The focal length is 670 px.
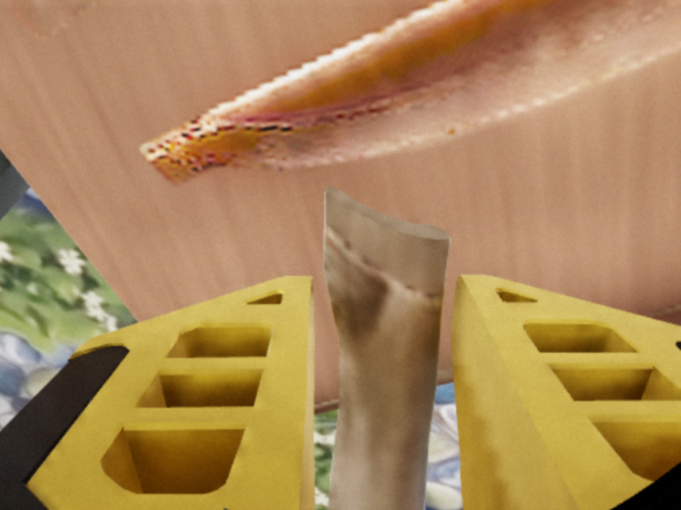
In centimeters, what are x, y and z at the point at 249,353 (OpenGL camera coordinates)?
(-1.1, -1.2, -8.3)

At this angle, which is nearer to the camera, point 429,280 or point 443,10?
point 429,280

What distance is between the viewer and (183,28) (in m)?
0.152

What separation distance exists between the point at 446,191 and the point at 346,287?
80 millimetres

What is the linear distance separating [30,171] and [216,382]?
13.6 centimetres

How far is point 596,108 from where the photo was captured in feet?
0.493

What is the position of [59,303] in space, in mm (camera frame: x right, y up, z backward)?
(-240, -41, -575)

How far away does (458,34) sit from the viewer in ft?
0.474

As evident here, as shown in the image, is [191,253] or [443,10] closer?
[443,10]

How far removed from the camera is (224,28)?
0.493 ft

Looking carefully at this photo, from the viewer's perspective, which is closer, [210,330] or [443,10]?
[210,330]

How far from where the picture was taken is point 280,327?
7.9cm

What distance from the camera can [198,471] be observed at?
62 mm

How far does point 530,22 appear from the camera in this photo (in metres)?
0.141

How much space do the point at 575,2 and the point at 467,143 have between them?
3.8 cm

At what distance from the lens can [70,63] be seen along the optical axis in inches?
6.30

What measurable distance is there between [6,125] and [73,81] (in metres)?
0.025
